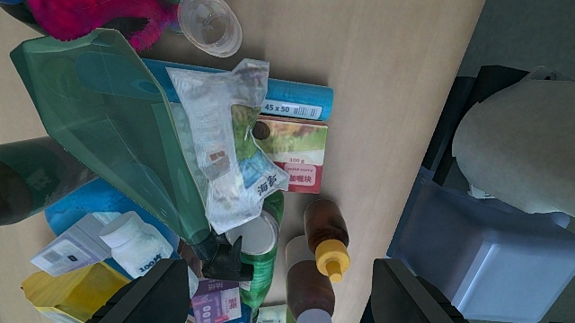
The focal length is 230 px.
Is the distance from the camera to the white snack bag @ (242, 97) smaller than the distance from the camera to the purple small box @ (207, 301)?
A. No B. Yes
B.
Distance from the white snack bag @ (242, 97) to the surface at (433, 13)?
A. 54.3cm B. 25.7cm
B.
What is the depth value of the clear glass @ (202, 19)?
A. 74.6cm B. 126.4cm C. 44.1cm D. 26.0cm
D.
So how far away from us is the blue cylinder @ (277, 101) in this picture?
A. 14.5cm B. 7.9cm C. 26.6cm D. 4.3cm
C.
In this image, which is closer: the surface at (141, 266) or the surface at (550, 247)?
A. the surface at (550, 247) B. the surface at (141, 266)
B.
